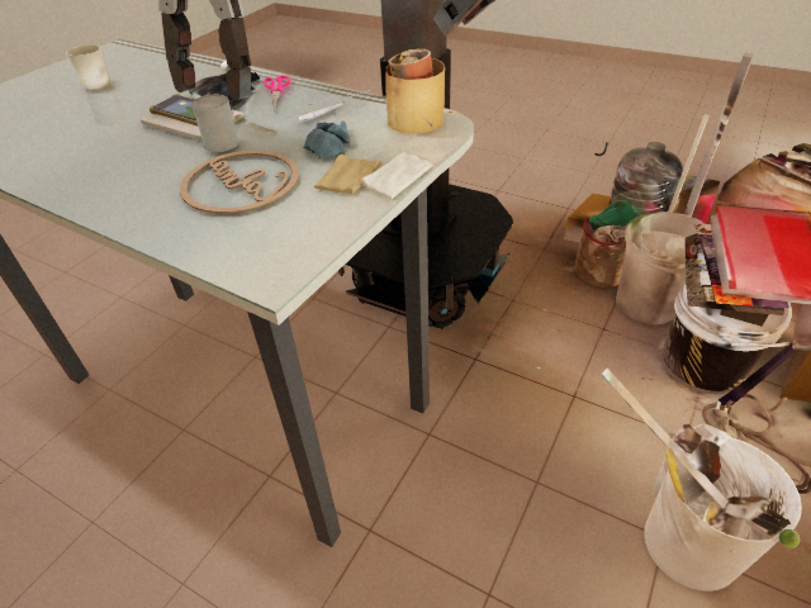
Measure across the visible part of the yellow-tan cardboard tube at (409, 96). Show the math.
Real span ≈ 10.8 cm
Opposite edges: (386, 96), (444, 96)
Span in the image = 444 − 386 = 58 px
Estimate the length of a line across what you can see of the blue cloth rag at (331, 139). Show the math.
Real span ≈ 8.6 cm
Opposite edges: (305, 142), (350, 137)
Span in the image = √((350 − 305)² + (142 − 137)²) = 45 px
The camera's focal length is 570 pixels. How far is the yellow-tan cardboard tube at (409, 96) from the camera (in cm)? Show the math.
Distance from the camera = focal length × real span / span in the image = 570 × 10.8 / 58 = 106.1 cm
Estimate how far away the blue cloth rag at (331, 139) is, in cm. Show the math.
Distance from the camera = focal length × real span / span in the image = 570 × 8.6 / 45 = 108.9 cm
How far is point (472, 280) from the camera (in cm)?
178.6
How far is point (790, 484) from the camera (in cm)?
111.8
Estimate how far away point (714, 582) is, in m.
1.186
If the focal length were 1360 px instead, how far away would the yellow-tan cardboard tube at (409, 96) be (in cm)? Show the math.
Distance from the camera = focal length × real span / span in the image = 1360 × 10.8 / 58 = 253.2 cm
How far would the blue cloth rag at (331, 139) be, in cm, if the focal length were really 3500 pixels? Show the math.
Distance from the camera = focal length × real span / span in the image = 3500 × 8.6 / 45 = 668.9 cm
